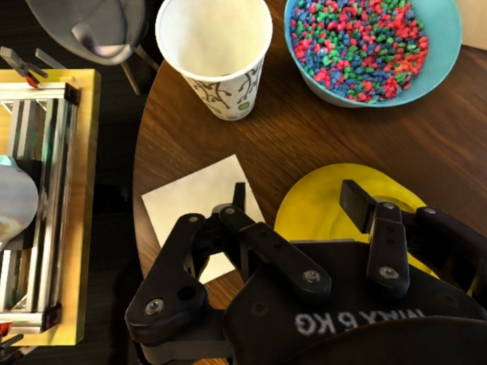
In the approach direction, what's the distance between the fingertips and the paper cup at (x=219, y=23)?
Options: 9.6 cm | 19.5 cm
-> 9.6 cm
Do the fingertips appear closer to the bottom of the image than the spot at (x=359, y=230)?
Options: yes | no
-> no
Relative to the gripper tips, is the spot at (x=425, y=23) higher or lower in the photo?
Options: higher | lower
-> higher
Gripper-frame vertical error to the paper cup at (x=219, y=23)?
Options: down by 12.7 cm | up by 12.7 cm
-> up by 12.7 cm
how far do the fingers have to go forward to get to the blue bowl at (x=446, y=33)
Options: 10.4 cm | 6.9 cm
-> 10.4 cm
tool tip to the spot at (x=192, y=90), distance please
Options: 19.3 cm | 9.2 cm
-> 19.3 cm
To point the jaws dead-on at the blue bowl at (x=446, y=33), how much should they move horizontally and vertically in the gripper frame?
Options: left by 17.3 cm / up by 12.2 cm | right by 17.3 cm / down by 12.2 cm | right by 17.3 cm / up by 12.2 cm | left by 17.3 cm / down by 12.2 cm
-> right by 17.3 cm / up by 12.2 cm
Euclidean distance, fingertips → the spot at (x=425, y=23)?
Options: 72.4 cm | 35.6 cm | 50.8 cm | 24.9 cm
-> 24.9 cm
